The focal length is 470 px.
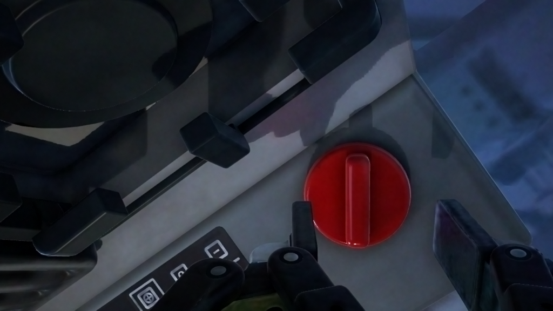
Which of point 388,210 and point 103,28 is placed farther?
point 388,210

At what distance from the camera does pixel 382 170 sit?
7.29 inches

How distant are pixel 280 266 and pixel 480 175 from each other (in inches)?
4.39

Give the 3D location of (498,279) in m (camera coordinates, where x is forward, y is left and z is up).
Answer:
(0.110, -0.053, -0.029)

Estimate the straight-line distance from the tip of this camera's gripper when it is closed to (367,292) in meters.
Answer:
0.048

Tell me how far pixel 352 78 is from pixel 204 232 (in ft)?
0.314

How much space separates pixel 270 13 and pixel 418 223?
0.429 ft

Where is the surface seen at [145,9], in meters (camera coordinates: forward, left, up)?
(0.093, 0.026, 0.029)

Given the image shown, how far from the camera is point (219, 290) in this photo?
107 mm

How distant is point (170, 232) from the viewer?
199 millimetres

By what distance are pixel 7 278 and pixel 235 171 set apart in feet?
0.271

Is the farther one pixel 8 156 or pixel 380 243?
pixel 380 243

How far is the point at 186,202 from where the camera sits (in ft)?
0.589

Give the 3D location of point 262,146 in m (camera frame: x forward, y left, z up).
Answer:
(0.172, 0.005, 0.003)

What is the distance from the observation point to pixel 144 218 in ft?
0.566

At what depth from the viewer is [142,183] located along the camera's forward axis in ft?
0.489

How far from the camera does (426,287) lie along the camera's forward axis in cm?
19.6

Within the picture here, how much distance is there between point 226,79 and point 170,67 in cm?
3.5

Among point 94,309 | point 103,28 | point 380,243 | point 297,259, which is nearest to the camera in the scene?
point 103,28

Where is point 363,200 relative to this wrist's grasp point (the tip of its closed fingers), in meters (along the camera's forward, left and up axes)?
(0.008, 0.001, 0.007)

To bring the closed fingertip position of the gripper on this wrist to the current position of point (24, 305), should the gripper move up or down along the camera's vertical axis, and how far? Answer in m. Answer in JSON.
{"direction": "down", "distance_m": 0.029}

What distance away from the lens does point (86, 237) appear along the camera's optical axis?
0.135m

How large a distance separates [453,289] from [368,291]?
36 mm

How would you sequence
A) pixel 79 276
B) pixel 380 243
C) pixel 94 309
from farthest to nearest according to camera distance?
pixel 94 309 → pixel 380 243 → pixel 79 276

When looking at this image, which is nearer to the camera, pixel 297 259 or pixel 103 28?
pixel 103 28

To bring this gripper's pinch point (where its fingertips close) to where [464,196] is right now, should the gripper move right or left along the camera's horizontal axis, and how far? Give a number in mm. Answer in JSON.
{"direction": "right", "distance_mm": 43}

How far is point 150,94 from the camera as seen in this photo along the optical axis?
0.401ft
